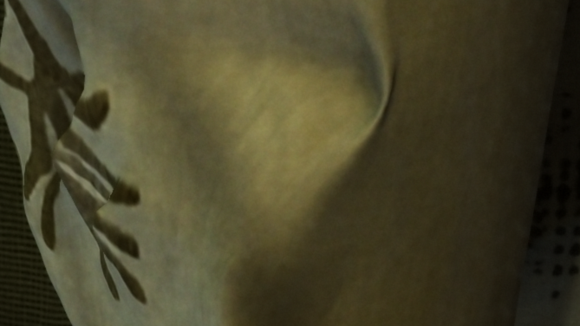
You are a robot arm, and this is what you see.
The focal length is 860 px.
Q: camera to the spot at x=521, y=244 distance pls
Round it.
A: 16 cm
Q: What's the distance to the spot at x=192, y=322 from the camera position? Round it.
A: 12 cm
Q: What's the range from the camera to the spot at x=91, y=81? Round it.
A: 12 cm
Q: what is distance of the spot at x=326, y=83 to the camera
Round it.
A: 11 cm
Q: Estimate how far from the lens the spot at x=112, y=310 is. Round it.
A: 14 cm
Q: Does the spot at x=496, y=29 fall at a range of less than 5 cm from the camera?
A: no
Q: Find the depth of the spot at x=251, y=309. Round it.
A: 11 cm
